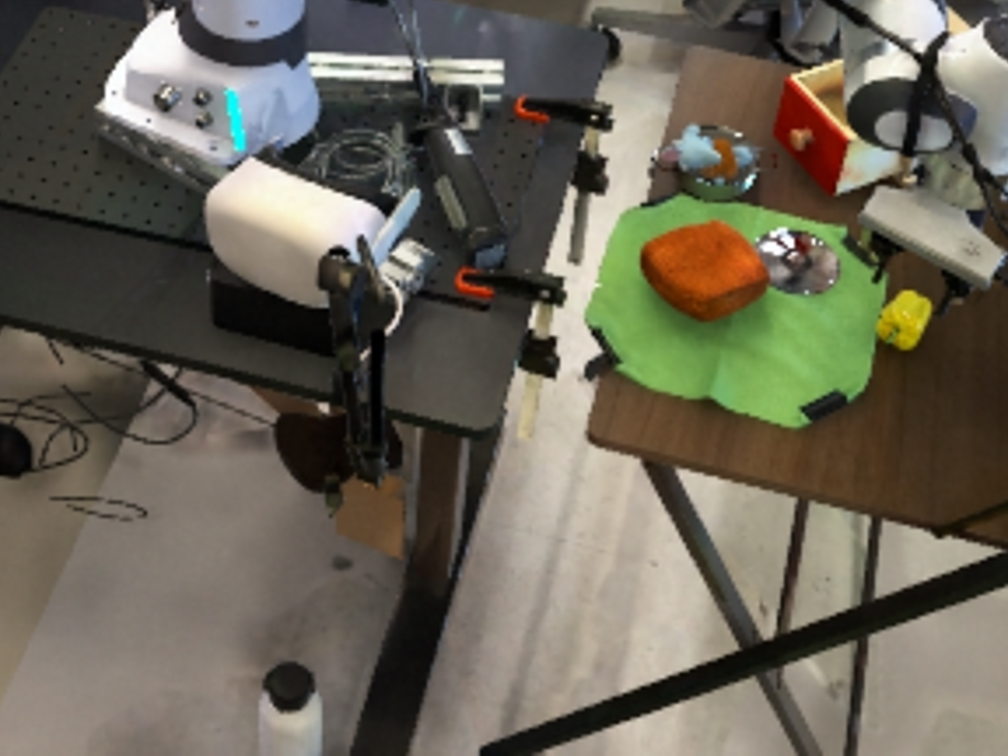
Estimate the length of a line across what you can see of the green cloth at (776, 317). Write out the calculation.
True size ≈ 29.6 cm
Endpoints: (598, 273), (874, 342)
Size in pixels = √((874 - 598)² + (342 - 273)²) = 284 px
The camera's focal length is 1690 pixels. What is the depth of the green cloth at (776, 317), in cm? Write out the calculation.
Depth = focal length · true size / size in pixels = 1690 · 29.6 / 284 = 176.1 cm
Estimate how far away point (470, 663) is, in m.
2.262
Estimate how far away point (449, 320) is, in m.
1.670
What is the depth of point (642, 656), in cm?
228.2
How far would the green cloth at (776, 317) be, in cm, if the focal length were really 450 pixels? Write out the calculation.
Depth = focal length · true size / size in pixels = 450 · 29.6 / 284 = 46.9 cm
